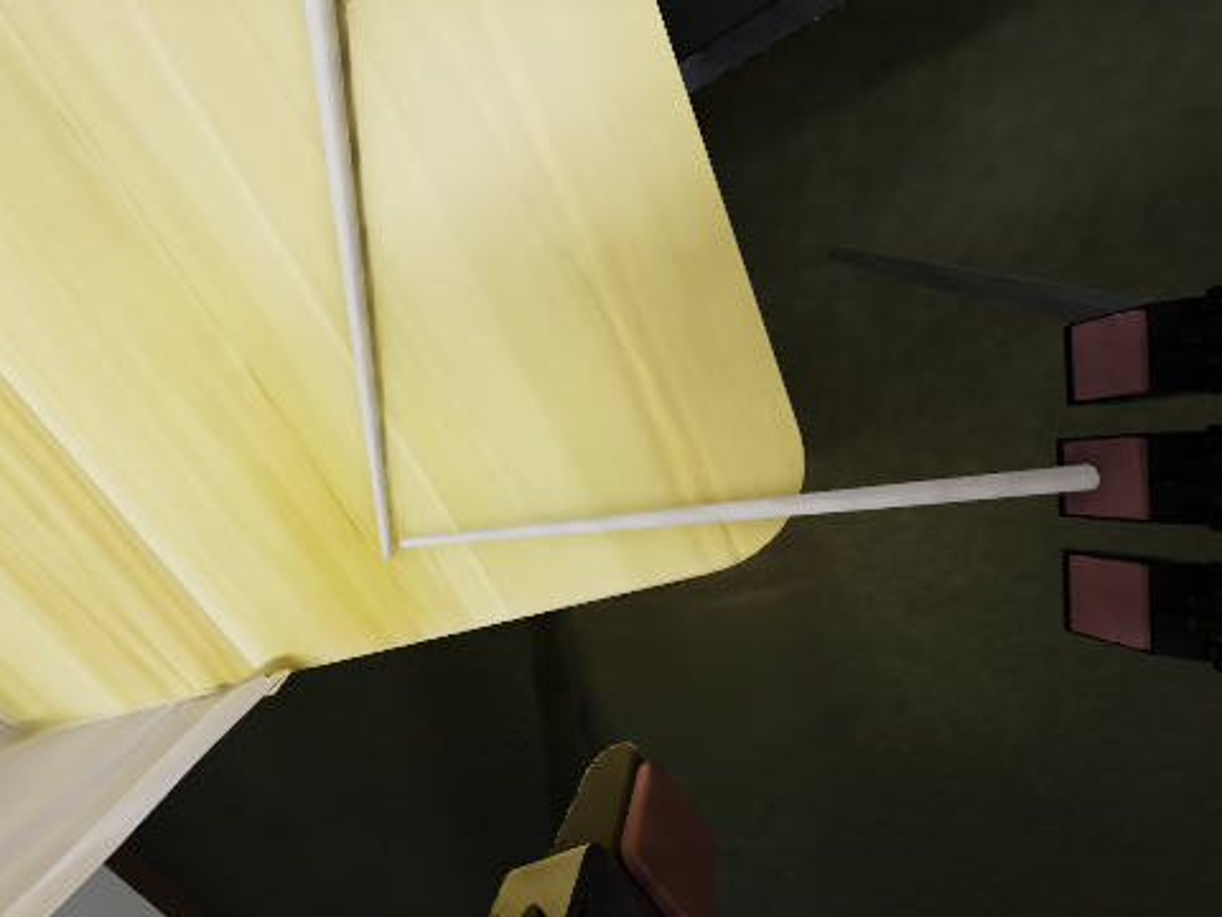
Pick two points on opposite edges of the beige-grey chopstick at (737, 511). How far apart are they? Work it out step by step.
Actual size ≈ 24.7 cm
Edges: (402, 545), (1099, 475)
Apparent size = √((1099 - 402)² + (545 - 475)²) = 701 px
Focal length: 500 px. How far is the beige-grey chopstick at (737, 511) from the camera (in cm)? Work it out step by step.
Distance from the camera = focal length × actual size / apparent size = 500 × 24.7 / 701 = 17.6 cm
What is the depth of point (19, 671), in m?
0.355
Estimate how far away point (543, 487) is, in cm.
20.1
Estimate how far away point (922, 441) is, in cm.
88.3
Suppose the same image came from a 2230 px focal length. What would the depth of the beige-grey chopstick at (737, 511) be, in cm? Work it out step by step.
Distance from the camera = focal length × actual size / apparent size = 2230 × 24.7 / 701 = 78.6 cm
